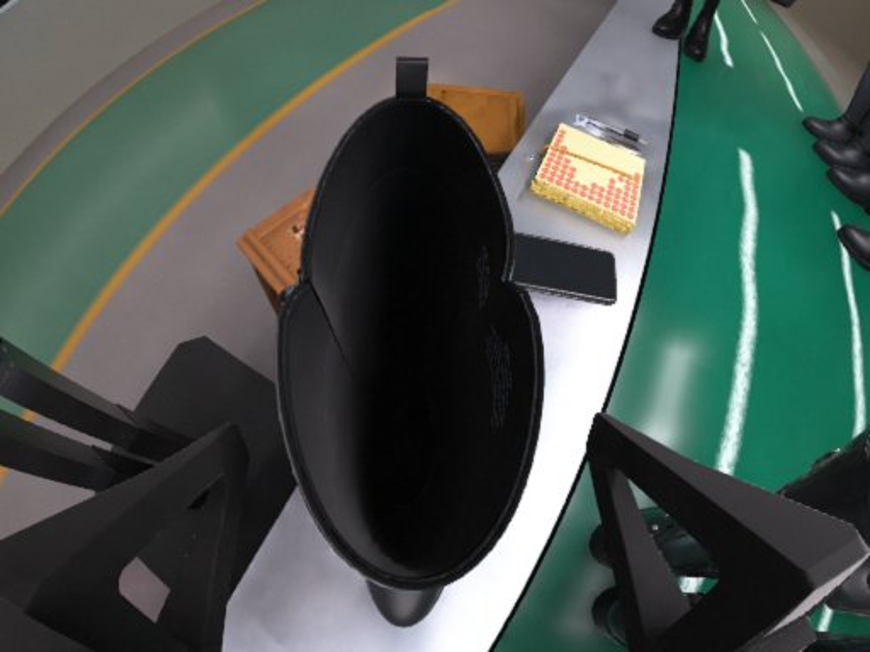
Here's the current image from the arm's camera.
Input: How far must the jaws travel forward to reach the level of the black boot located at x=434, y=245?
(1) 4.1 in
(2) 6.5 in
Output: (1)
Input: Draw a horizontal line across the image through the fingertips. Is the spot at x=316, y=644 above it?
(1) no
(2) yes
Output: (1)
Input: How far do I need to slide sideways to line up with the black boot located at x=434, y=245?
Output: Right 0.4 in
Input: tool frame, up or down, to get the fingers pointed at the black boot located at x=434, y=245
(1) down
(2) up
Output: (2)
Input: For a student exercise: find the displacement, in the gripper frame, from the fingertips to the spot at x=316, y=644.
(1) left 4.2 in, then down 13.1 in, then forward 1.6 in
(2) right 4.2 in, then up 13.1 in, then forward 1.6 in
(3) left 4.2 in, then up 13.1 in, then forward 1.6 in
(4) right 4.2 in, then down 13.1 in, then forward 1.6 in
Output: (1)
